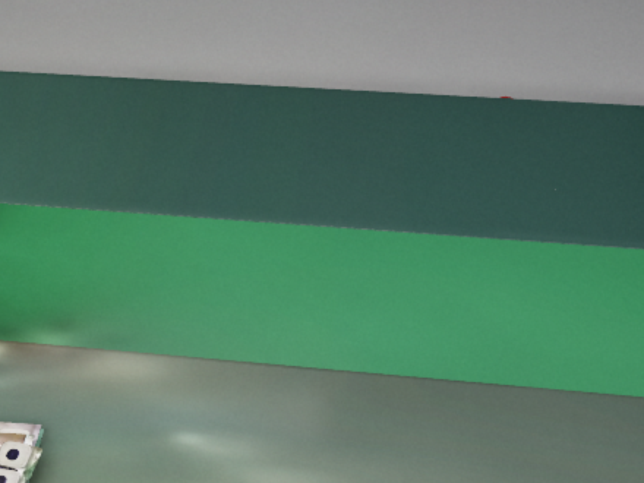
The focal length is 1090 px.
### How far is point (308, 328) from me, looking through this camera?
It's roughly 1.65 m from the lens.

### Is point (220, 174) further away from the camera than point (466, 455)? Answer yes or no.
Yes

### is the camera less than 3.6 m away from point (486, 226)
Answer yes or no.
Yes

### Tell me how far it is between point (466, 455) and point (618, 252).
Close to 0.46 m.

